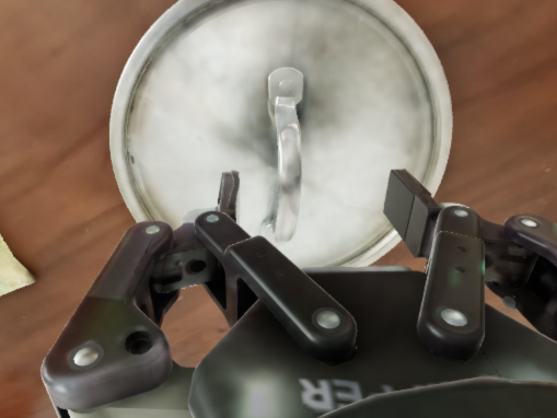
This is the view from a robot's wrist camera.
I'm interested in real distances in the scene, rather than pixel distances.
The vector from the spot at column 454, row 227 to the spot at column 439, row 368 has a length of 2 inches.
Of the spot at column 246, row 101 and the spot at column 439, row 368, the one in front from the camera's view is the spot at column 439, row 368.
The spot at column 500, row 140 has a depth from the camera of 10 inches.
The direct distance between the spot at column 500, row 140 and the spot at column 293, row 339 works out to 10 inches.
